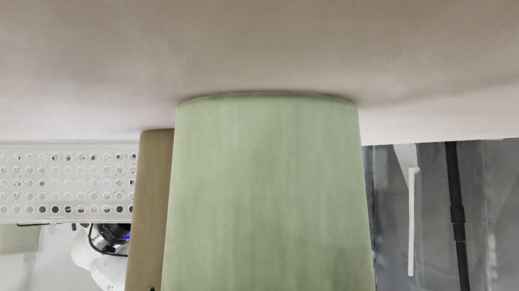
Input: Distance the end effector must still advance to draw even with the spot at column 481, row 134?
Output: around 165 mm
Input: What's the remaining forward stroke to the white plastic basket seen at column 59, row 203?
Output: around 184 mm
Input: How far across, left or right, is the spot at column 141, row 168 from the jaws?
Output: left: 85 mm
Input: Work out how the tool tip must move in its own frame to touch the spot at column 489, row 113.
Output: right: 92 mm / up: 72 mm / forward: 30 mm
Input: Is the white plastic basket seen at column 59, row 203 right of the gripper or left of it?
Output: left
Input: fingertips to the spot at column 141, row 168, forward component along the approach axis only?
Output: around 85 mm
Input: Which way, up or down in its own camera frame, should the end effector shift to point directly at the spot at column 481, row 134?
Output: up
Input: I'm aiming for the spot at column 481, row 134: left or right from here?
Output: right
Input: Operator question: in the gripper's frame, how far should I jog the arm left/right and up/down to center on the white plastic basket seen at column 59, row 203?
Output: left: 203 mm / down: 42 mm
